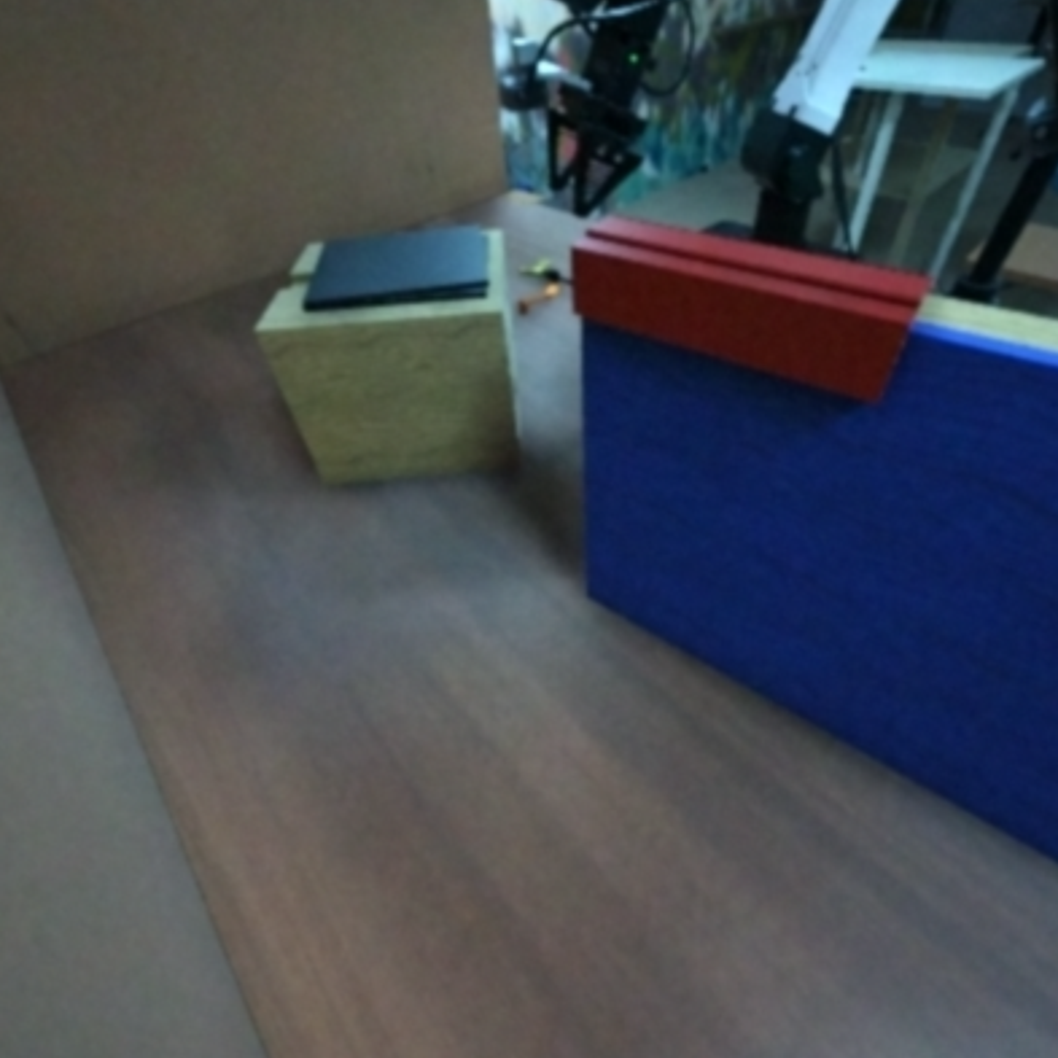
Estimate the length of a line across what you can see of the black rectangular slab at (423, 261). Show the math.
Physical size ≈ 13.0 cm
Edges: (312, 275), (484, 254)
Apparent size = sqrt((484 - 312)^2 + (275 - 254)^2) = 173 px
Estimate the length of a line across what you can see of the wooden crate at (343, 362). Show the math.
Physical size ≈ 17.4 cm
Edges: (271, 368), (513, 347)
Apparent size = sqrt((513 - 271)^2 + (368 - 347)^2) = 243 px
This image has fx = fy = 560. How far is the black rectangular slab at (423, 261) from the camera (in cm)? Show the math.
Depth = focal length * physical size / apparent size = 560 * 13.0 / 173 = 42.1 cm
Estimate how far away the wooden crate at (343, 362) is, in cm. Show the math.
Depth = focal length * physical size / apparent size = 560 * 17.4 / 243 = 40.1 cm
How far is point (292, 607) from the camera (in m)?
0.394
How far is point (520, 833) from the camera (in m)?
0.287
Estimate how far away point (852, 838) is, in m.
0.278
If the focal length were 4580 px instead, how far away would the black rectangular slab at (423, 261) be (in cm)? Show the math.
Depth = focal length * physical size / apparent size = 4580 * 13.0 / 173 = 344.2 cm
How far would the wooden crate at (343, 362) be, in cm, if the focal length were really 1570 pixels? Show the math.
Depth = focal length * physical size / apparent size = 1570 * 17.4 / 243 = 112.4 cm
